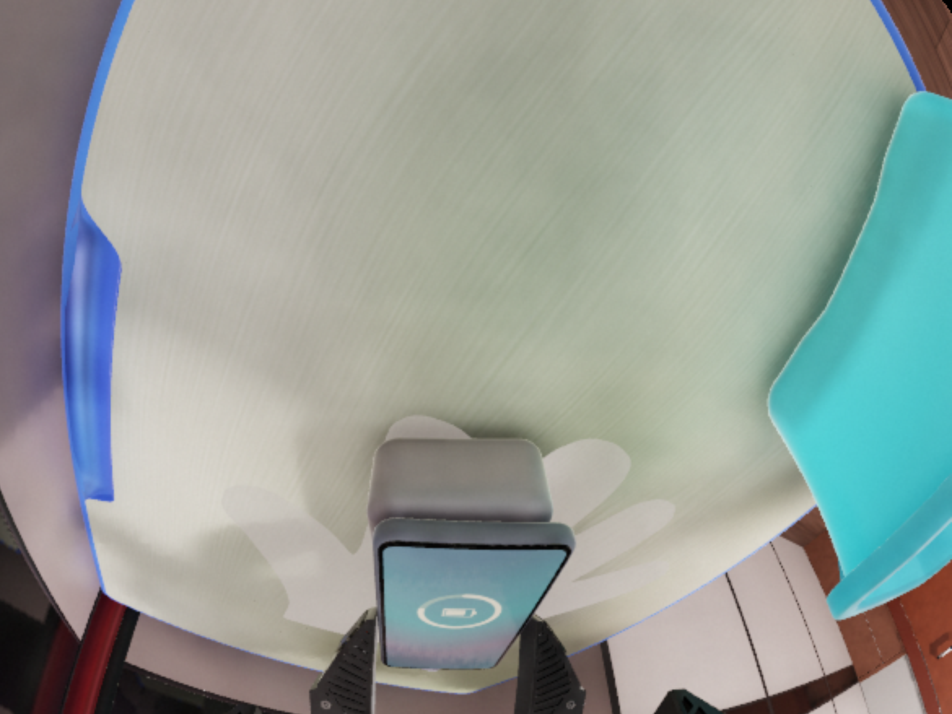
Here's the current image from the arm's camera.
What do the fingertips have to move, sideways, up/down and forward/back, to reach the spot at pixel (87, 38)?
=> 11.2 centimeters to the left / 18.1 centimeters up / 3.5 centimeters forward
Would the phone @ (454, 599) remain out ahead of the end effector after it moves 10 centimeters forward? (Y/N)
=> N
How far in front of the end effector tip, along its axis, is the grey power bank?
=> 7.1 centimeters
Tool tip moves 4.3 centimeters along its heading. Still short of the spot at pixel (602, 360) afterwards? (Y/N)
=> Y
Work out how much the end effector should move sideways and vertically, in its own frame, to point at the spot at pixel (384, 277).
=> 2.3 centimeters to the left / 9.5 centimeters up
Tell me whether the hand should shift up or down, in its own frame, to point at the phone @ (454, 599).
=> down
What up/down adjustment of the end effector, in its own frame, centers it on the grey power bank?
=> 2.5 centimeters up
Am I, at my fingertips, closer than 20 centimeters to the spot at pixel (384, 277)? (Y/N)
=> Y
